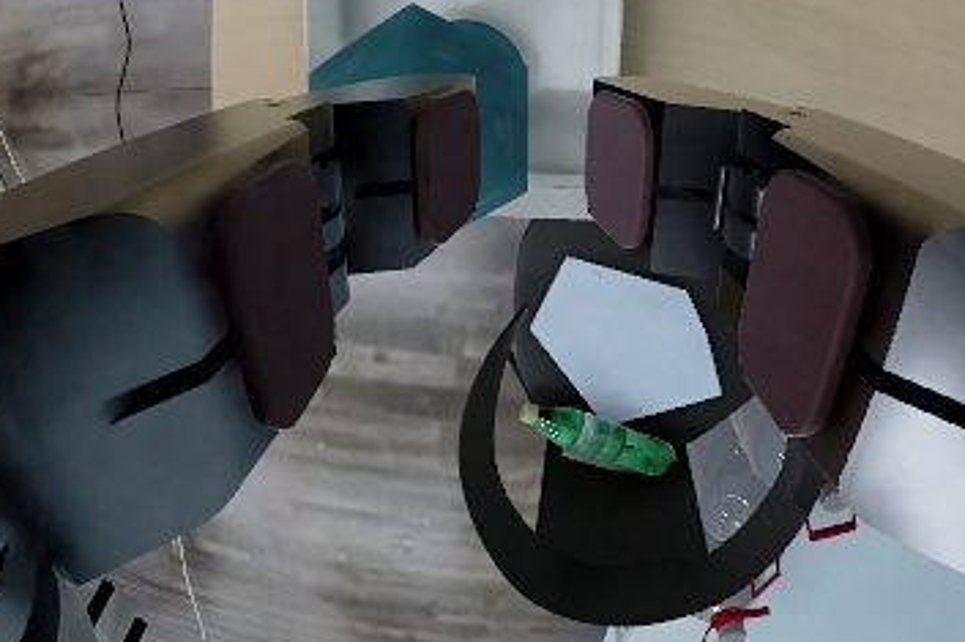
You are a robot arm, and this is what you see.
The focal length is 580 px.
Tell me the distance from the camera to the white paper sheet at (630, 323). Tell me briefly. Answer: The white paper sheet at (630, 323) sits about 86.3 cm away.
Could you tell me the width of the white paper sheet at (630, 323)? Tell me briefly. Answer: Roughly 23.2 cm.
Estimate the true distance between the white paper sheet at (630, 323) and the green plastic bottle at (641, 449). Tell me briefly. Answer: It comes to 21.8 cm.
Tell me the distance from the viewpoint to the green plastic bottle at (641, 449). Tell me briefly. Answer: 90.3 cm from the camera.
